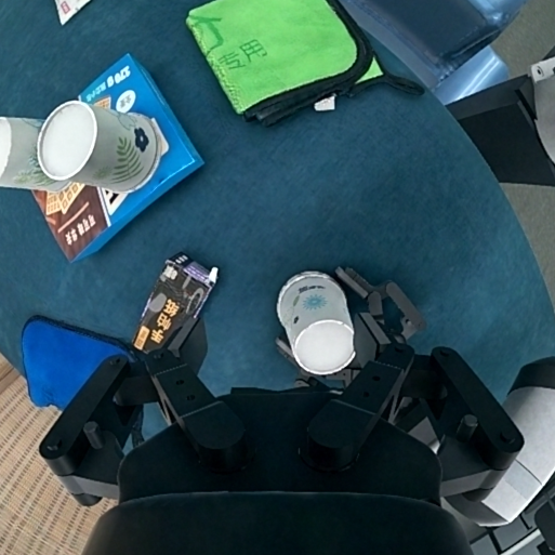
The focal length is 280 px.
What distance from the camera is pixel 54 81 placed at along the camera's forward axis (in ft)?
0.688

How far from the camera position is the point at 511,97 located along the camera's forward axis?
0.806 feet

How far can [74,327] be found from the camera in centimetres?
29.8

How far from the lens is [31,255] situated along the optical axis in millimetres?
272

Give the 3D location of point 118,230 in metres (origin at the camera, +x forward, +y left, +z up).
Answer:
(0.267, 0.170, 0.052)

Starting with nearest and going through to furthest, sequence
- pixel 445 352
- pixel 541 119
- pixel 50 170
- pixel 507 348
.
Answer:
1. pixel 445 352
2. pixel 50 170
3. pixel 541 119
4. pixel 507 348

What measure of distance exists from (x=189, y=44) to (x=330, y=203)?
0.745 ft

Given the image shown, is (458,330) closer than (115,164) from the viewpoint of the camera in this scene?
No

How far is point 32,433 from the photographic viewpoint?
462 millimetres

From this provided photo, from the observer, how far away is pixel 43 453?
0.154ft

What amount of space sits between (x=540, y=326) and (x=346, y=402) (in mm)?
480

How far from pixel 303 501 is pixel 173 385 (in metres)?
0.063

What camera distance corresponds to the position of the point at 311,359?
214mm

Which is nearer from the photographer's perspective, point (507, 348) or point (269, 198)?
point (269, 198)

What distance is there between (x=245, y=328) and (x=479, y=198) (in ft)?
1.022

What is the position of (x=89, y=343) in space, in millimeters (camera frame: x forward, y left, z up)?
(301, 243, -82)

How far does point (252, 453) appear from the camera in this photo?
58mm
